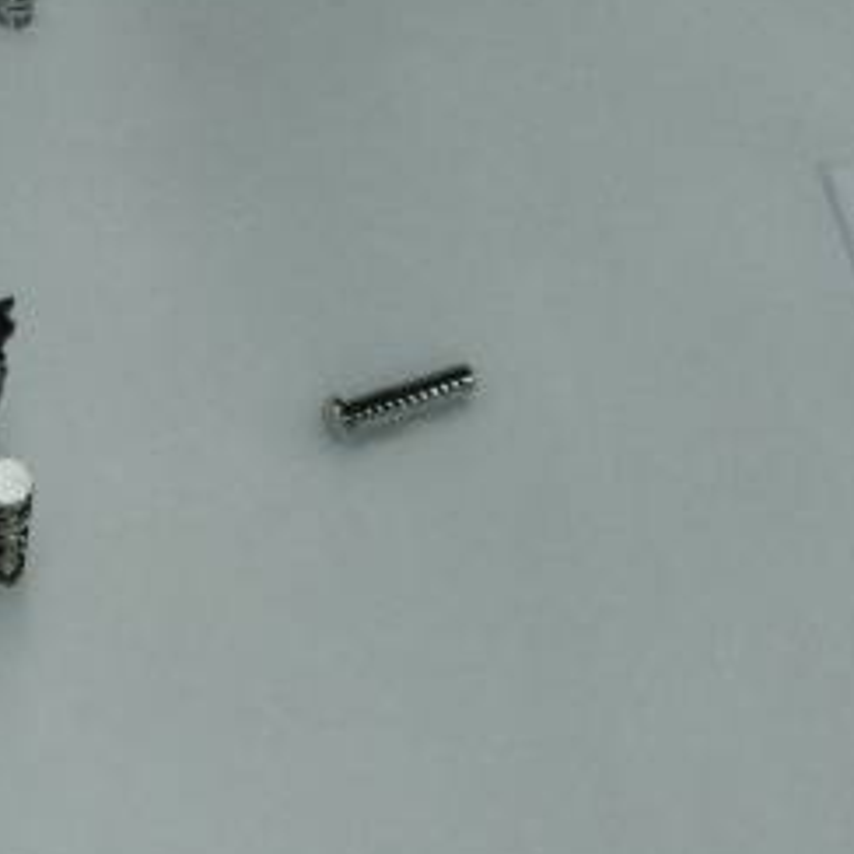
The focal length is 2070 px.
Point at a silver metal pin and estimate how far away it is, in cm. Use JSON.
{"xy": [372, 404], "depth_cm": 75.4}
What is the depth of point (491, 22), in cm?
90.3
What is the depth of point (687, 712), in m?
0.721
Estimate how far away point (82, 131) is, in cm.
81.9
